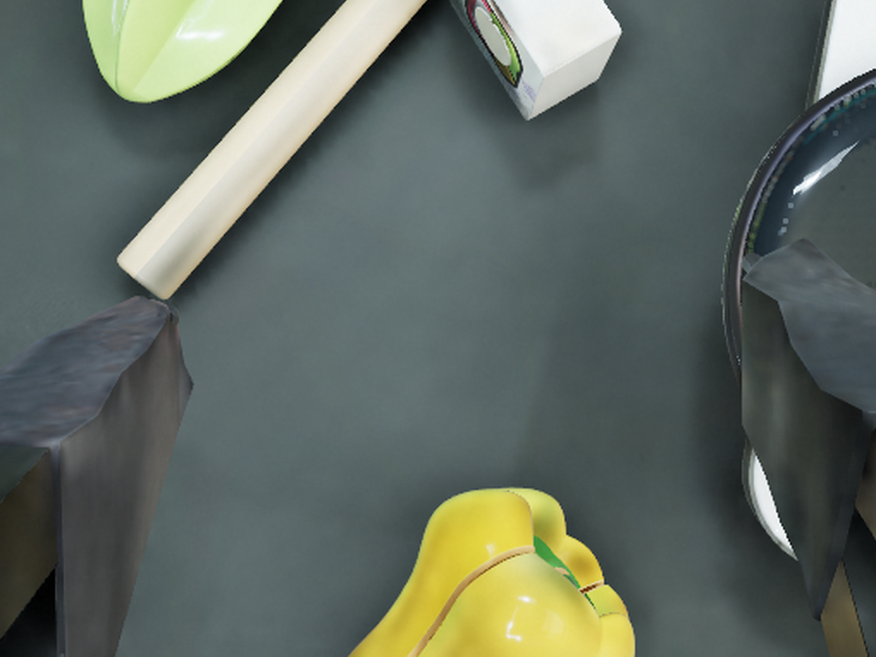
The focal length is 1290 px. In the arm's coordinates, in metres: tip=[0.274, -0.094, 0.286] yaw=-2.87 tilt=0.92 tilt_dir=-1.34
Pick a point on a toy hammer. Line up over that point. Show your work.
Toy hammer: pixel (214, 198)
Going straight down, the gripper lands at: (415, 419)
Error right in the image ≈ -0.047 m
Error up in the image ≈ 0.050 m
Image right, in the arm's axes = (cos(yaw), sin(yaw)) = (cos(-2.87), sin(-2.87)) = (-0.963, -0.268)
Image up, in the arm's axes = (-sin(yaw), cos(yaw)) = (0.268, -0.963)
Move = error right × image right + error up × image up = -0.047 × (-0.963, -0.268) + 0.050 × (0.268, -0.963) = (0.059, -0.036) m
New position = tip + move = (0.274, -0.094) + (0.059, -0.036) = (0.333, -0.130) m
Distance to move = √(0.059² + (-0.036)²) = 0.069 m
Lined up before moving (within 0.02 m)? 0.069 ≥ 0.02, so no
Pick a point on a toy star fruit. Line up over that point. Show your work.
Toy star fruit: pixel (202, 4)
Going straight down, the gripper lands at: (415, 419)
Error right in the image ≈ -0.050 m
Error up in the image ≈ 0.092 m
Image right, in the arm's axes = (cos(yaw), sin(yaw)) = (cos(-2.87), sin(-2.87)) = (-0.963, -0.268)
Image up, in the arm's axes = (-sin(yaw), cos(yaw)) = (0.268, -0.963)
Move = error right × image right + error up × image up = -0.050 × (-0.963, -0.268) + 0.092 × (0.268, -0.963) = (0.073, -0.075) m
New position = tip + move = (0.274, -0.094) + (0.073, -0.075) = (0.347, -0.169) m
Distance to move = √(0.073² + (-0.075)²) = 0.105 m
Lined up before moving (within 0.02 m)? 0.105 ≥ 0.02, so no
